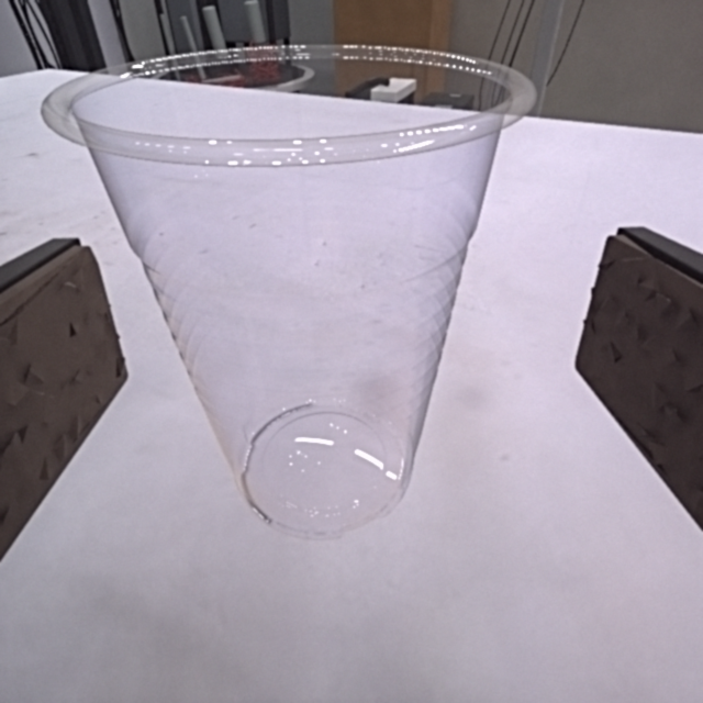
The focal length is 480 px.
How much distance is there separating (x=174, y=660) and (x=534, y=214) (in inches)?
9.77

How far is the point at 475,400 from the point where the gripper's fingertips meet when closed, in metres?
0.08

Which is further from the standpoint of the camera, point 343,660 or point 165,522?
point 165,522

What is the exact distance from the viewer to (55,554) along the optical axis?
0.370 ft

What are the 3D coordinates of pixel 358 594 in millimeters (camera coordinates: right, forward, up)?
(2, 105, -53)

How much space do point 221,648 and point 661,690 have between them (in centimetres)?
8.5

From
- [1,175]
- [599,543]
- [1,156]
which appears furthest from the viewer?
[1,156]

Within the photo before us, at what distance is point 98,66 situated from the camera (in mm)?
1228

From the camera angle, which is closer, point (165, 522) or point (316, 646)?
point (316, 646)

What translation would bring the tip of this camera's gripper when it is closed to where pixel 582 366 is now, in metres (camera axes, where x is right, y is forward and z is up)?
(0.040, 0.002, -0.009)

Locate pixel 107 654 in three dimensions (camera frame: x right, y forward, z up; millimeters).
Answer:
(-49, 96, -60)

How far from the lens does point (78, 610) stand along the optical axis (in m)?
0.10

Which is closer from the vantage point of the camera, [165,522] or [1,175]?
[165,522]

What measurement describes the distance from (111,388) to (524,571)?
0.09 metres

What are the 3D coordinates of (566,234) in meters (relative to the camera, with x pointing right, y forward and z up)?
(0.106, 0.238, 0.058)

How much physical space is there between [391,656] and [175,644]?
0.04 meters

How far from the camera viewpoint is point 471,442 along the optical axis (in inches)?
5.41

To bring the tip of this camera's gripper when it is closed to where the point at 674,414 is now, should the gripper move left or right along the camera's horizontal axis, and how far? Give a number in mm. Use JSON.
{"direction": "right", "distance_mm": 40}

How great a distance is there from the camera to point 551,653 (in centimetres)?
9.6

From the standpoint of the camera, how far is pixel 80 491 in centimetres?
12.6

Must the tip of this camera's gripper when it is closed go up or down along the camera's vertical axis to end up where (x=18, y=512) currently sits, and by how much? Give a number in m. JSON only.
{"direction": "down", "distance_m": 0.026}

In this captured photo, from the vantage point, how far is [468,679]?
0.09 meters

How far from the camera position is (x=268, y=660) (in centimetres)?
9.5

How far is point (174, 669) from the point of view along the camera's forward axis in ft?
0.31

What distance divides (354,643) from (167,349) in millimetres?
116

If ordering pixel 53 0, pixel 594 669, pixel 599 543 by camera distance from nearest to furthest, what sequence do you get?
pixel 594 669 → pixel 599 543 → pixel 53 0

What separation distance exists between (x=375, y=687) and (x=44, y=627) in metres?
0.07
